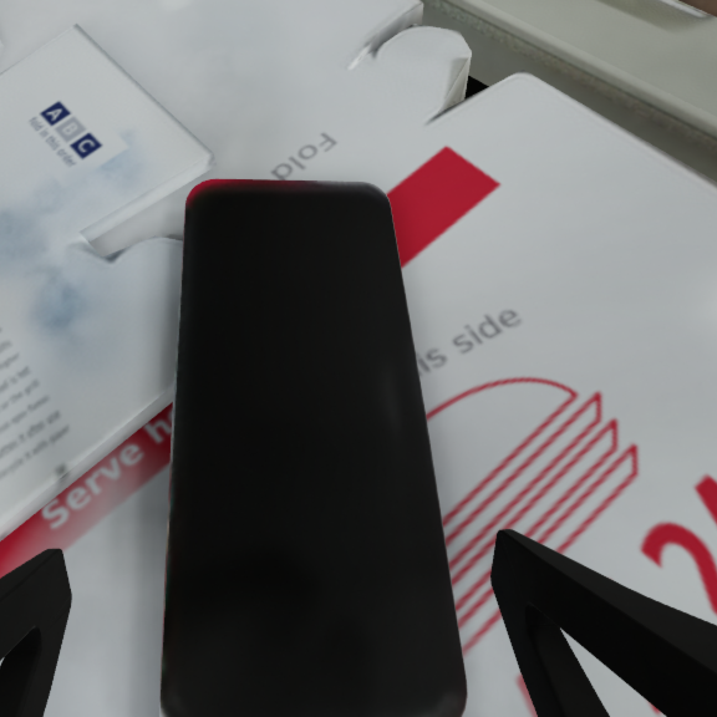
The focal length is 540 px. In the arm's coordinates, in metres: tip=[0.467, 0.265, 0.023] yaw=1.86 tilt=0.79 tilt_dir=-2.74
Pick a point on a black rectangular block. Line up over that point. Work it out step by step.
Black rectangular block: at (288, 269)
Going straight down, the gripper lands at: (296, 568)
Gap right in the image ~ 0.003 m
Gap up in the image ~ 0.093 m
Image right, in the arm's axes = (cos(yaw), sin(yaw)) = (cos(1.86), sin(1.86)) = (-0.285, 0.958)
Image up, in the arm's axes = (-sin(yaw), cos(yaw)) = (-0.958, -0.285)
Move = gap right * image right + gap up * image up = 0.003 * (-0.285, 0.958) + 0.093 * (-0.958, -0.285) = (-0.090, -0.024) m
Goal = tip + move = (0.467, 0.265) + (-0.090, -0.024) = (0.377, 0.241) m
Length of the move = sqrt((-0.090)**2 + (-0.024)**2) = 0.093 m
Already lined up (within 0.02 m)? 0.093 >= 0.02, so no
